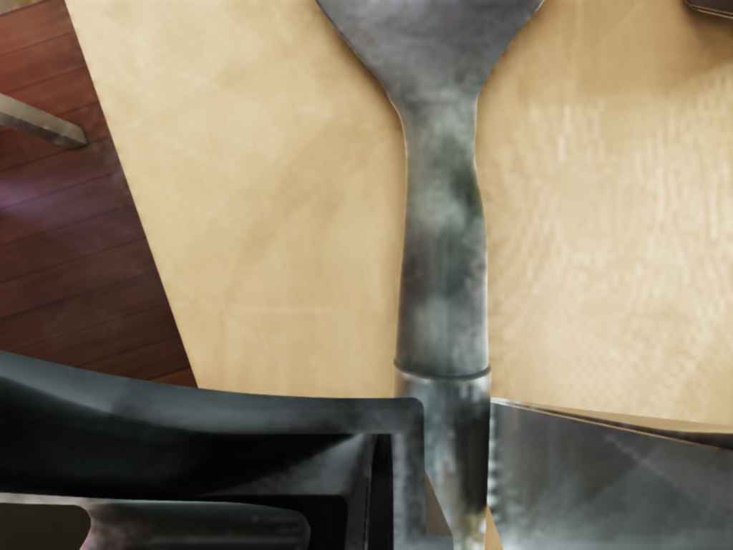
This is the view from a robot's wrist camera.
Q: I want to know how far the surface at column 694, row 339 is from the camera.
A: 4.6 in
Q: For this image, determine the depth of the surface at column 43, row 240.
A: 33.5 in
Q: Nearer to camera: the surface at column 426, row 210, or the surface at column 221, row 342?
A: the surface at column 426, row 210
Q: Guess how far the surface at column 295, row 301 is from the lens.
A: 4.6 in
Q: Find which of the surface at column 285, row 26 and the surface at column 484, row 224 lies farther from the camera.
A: the surface at column 285, row 26
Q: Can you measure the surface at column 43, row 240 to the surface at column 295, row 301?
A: 40.0 in
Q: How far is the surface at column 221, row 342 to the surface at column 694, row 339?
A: 5.7 in
